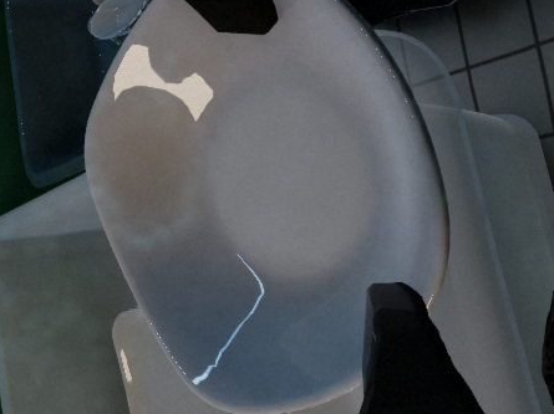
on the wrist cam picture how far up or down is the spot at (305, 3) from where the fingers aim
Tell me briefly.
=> 4.9 cm up in the tool frame.
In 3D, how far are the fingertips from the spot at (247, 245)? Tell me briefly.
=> 10.7 cm from the fingertips.
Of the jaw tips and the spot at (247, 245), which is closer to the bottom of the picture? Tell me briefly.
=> The jaw tips are closer to the bottom edge than the spot at (247, 245).
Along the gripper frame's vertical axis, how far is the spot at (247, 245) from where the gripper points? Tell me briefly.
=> Go 3.5 cm down.
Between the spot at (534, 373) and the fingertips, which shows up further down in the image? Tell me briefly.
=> In the image, the spot at (534, 373) appears further down.
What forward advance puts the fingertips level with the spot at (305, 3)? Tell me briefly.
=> 6.5 cm.
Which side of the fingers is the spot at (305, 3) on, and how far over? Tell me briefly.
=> Looks like 2.7 cm left.
